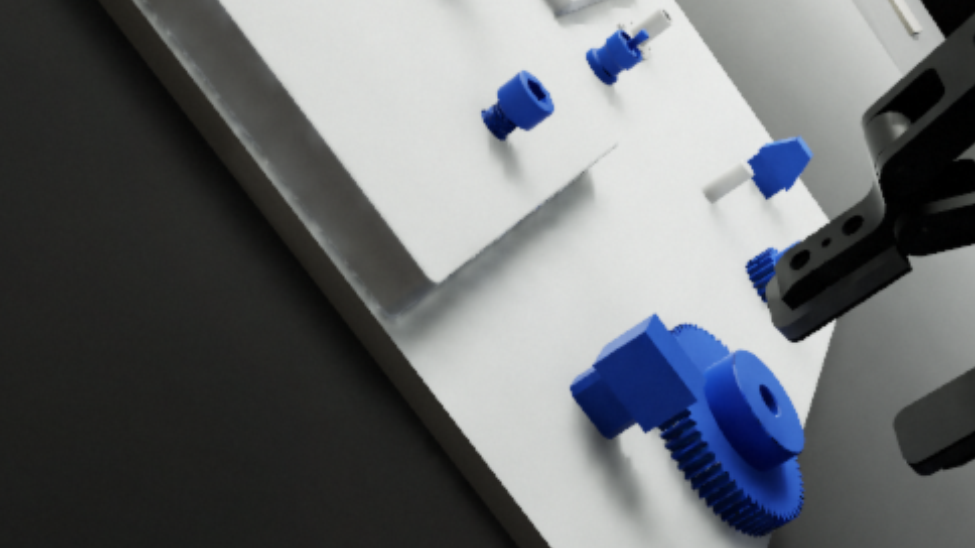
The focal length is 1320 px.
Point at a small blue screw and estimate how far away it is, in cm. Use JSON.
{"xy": [520, 97], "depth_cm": 31.8}
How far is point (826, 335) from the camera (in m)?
0.523
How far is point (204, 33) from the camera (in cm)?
25.6
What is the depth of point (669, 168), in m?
0.473
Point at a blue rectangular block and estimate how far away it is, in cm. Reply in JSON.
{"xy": [625, 377], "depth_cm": 30.8}
